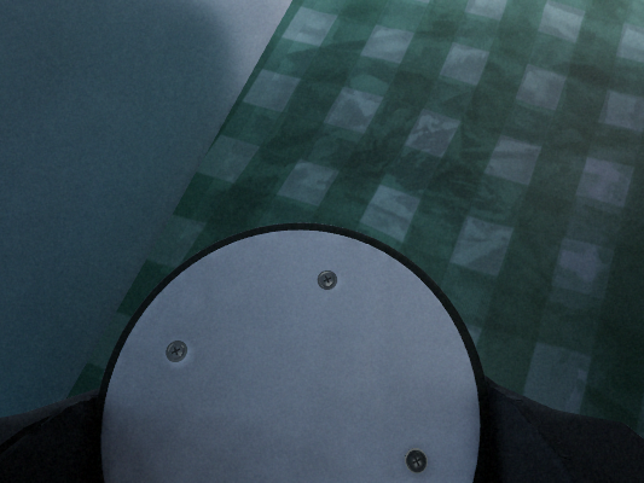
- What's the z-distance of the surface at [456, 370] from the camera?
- Around 2.7in
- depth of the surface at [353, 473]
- Around 2.5in
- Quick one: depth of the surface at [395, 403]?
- Around 2.6in
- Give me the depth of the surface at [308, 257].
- Around 3.0in
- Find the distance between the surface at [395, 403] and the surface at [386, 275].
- Around 0.8in
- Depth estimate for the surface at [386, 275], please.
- Around 2.9in
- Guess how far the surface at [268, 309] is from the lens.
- Around 2.9in
